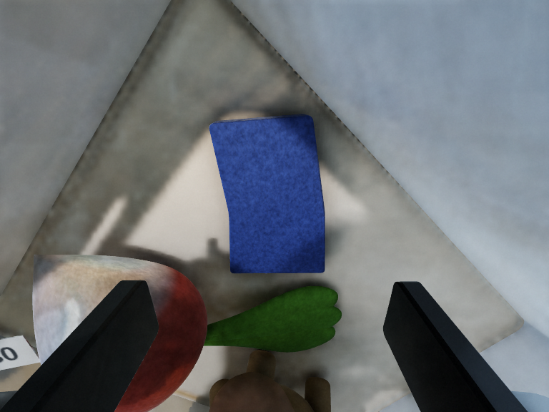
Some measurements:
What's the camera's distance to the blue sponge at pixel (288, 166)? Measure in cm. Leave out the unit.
11.8

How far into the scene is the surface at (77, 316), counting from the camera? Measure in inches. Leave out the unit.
3.8

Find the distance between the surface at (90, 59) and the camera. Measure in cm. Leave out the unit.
8.1

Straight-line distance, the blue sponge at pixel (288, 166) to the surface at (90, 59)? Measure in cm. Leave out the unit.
8.7

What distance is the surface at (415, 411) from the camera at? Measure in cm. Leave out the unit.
23.2

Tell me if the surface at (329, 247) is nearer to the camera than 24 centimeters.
Yes.

